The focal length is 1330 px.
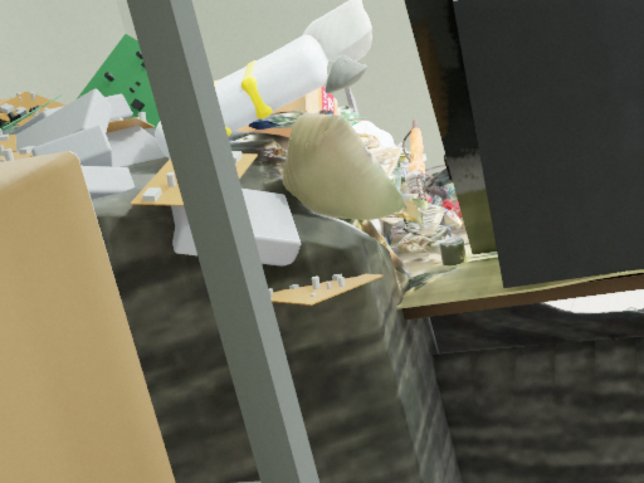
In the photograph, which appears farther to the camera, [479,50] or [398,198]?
[398,198]

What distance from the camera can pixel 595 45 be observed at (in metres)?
1.985

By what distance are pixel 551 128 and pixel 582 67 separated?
0.345ft

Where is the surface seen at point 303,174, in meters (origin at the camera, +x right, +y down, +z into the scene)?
(-0.029, -0.107, 2.110)

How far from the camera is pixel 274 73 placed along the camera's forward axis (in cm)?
217.8

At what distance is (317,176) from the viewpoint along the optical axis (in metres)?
2.108

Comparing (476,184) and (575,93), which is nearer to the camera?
(575,93)

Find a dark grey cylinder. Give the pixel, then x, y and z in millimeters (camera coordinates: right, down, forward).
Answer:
(457,254), at (234, 23, 2306)

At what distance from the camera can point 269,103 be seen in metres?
2.190

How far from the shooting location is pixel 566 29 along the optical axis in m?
1.989

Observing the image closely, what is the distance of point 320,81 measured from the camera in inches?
86.00

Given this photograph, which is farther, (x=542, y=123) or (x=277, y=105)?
(x=277, y=105)

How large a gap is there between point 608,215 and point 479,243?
1.003 feet

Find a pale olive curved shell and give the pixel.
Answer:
[335, 181]

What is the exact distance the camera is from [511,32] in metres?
2.010

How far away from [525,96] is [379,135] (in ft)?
2.638

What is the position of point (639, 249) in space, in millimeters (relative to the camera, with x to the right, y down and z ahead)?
(491, 13, 2055)

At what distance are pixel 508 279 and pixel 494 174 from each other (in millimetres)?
174

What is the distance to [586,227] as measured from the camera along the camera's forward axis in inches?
81.34
